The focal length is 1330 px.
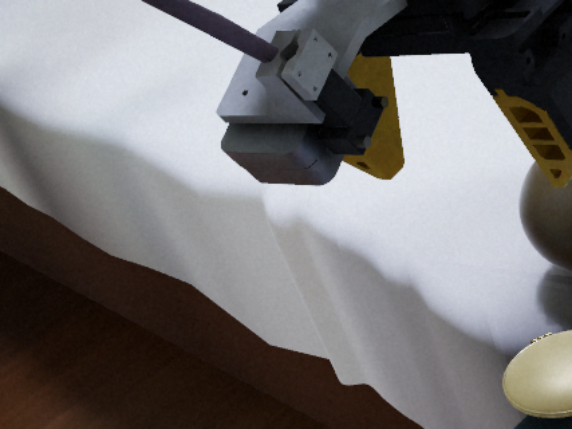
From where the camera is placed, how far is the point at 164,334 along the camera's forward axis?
210.2cm

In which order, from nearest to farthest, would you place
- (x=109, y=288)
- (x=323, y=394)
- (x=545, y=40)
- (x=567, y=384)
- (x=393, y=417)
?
1. (x=545, y=40)
2. (x=567, y=384)
3. (x=393, y=417)
4. (x=323, y=394)
5. (x=109, y=288)

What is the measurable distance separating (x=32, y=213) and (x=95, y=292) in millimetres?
177

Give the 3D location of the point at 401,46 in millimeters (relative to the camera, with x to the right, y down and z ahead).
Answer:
(43, -63, 496)

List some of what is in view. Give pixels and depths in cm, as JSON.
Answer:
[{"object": "gold round compact mirror", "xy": [559, 385], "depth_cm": 56.9}]

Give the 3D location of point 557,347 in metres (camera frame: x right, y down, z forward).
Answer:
(0.121, 0.059, 0.589)

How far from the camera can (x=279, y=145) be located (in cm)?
47.4

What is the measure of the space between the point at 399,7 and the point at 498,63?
0.137 feet

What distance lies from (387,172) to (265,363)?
1.254m

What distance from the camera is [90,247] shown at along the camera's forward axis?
2143mm

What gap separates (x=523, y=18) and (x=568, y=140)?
49 mm

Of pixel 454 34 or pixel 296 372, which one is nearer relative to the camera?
pixel 454 34

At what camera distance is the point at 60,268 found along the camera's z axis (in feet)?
7.715

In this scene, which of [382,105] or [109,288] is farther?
[109,288]

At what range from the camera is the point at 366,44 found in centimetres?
50.7

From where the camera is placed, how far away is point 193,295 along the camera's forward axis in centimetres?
189.1

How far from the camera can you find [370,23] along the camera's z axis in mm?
473

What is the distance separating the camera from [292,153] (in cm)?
46.9
